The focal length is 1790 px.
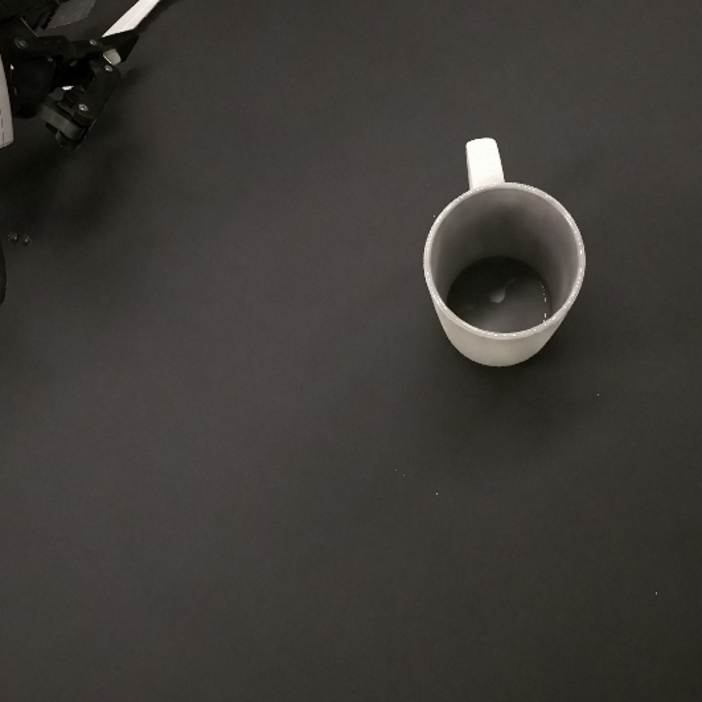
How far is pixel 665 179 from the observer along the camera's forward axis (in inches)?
42.57

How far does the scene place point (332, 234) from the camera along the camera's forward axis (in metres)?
1.087

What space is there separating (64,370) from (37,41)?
7.88 inches

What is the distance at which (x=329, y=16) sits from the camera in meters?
1.113

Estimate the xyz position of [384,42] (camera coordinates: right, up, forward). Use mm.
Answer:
(20, 190, 1107)

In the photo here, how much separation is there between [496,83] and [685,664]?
0.365 metres

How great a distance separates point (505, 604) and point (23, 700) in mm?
288

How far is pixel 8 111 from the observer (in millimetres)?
898

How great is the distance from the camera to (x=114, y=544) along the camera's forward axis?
1.060 meters

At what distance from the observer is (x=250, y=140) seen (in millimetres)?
1101

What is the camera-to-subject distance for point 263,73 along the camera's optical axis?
110.8cm

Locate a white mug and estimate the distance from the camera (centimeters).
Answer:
(473, 269), 107.2 centimeters

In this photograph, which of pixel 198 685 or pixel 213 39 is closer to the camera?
pixel 198 685

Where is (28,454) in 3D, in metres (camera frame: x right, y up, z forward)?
(-0.193, -0.062, 1.073)

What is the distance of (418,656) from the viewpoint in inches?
40.87

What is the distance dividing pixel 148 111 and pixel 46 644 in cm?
33.0
